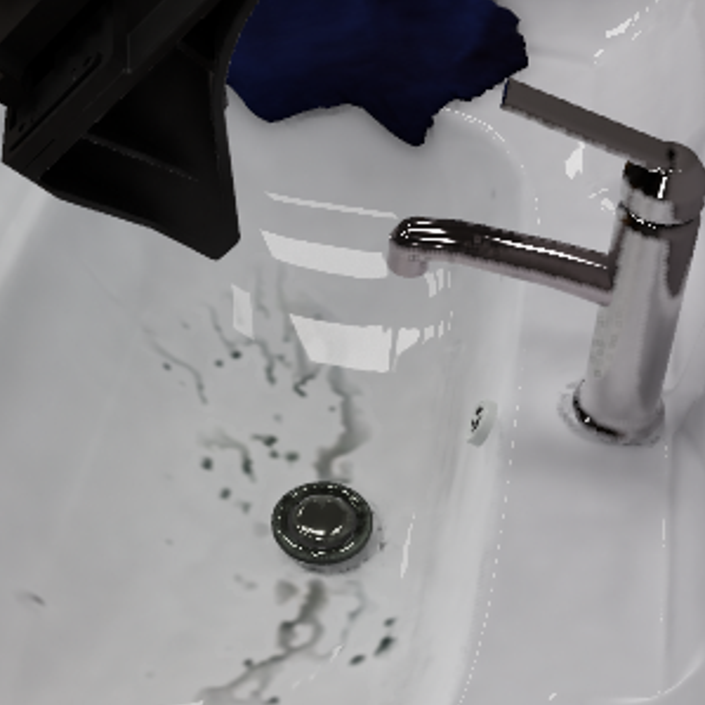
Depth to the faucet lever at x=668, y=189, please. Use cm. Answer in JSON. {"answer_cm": 65.5}
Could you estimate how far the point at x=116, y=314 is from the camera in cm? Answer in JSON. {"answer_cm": 92.1}
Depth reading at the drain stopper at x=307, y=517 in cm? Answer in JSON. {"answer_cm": 86.7}
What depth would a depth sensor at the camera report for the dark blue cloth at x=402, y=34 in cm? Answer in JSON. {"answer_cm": 99.1}
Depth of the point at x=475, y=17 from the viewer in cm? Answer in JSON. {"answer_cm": 99.8}
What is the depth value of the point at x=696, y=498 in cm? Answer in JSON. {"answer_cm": 68.8}
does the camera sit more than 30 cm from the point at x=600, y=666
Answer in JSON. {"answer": true}
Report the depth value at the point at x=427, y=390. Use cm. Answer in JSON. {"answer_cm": 94.1}
